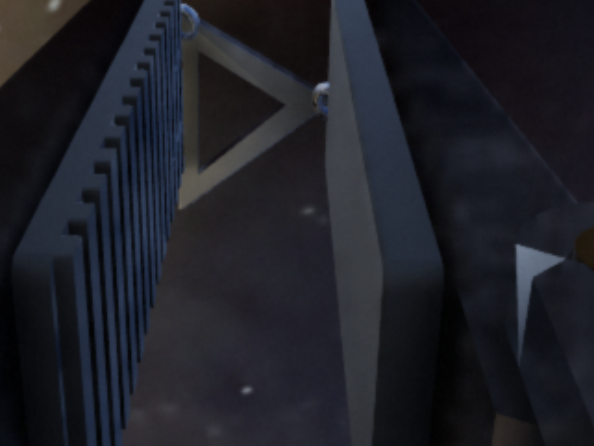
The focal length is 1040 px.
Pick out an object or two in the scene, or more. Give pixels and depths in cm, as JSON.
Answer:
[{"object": "triangle pendant", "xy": [298, 97], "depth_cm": 11.2}]

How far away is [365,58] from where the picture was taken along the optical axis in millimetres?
85

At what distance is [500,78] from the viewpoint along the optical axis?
0.133 meters

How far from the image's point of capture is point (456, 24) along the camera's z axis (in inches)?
5.13

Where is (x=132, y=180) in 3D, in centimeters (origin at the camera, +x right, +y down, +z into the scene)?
(-1.2, -0.3, 7.3)

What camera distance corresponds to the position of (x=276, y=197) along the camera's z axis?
140 mm

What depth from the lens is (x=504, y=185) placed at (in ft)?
0.194

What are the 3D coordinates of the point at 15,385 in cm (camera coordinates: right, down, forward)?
(-1.4, 0.8, 5.3)

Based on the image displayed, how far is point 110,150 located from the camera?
0.065 m

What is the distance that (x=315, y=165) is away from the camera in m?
0.138

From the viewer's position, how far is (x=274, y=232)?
0.142 m
